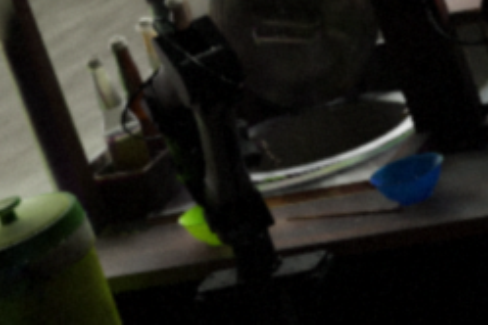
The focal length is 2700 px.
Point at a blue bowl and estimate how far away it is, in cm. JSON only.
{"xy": [416, 188], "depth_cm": 419.7}
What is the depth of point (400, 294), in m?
4.40
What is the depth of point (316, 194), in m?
4.42
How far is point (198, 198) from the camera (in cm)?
421.4
